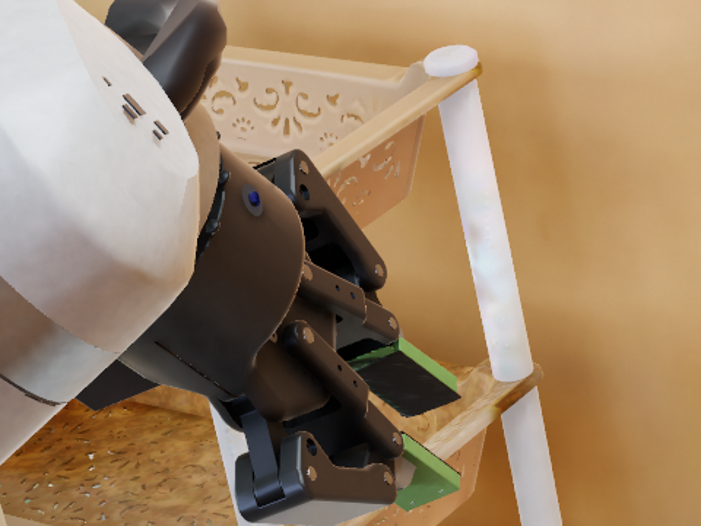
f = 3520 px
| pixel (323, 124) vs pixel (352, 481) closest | Pixel (352, 481) |
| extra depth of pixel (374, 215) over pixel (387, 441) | 0.275 m |
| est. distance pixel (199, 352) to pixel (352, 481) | 0.075 m |
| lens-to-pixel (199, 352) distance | 1.103 m |
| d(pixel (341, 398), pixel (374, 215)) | 0.299 m |
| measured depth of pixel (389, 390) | 1.225 m |
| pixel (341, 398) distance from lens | 1.154 m |
